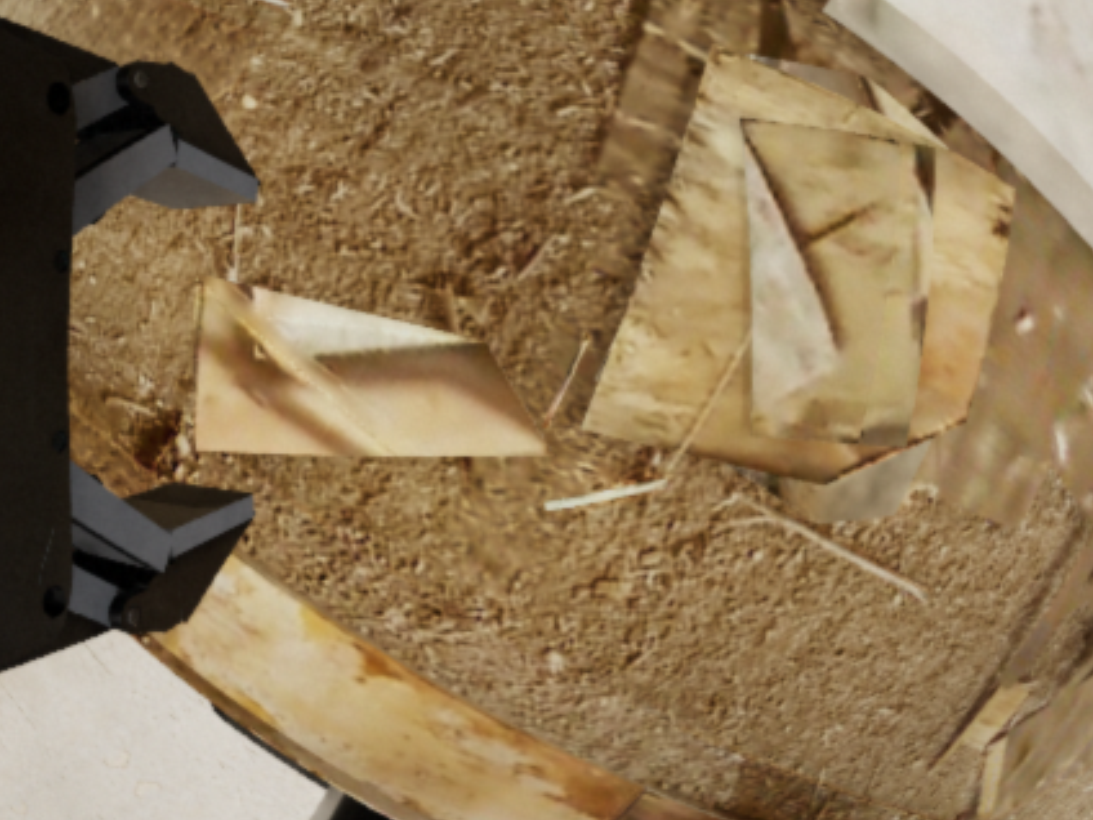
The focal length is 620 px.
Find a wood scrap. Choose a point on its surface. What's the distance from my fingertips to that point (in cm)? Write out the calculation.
Where the fingertips would meet: at (225, 347), depth ~ 16.2 cm
Wood scrap: at (429, 377), depth ~ 20.8 cm
Forward = object depth - fingertip depth = 20.8 - 16.2 = 4.6 cm
Right of the fingertips ~ 5.3 cm
Down from the fingertips ~ 1.1 cm
Total distance = sqrt(forward**2 + right**2 + down**2) = sqrt(4.6**2 + 5.3**2 + 1.1**2) = 7.1 cm
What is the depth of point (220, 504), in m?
0.137
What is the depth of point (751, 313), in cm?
19.1
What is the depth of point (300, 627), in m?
0.213
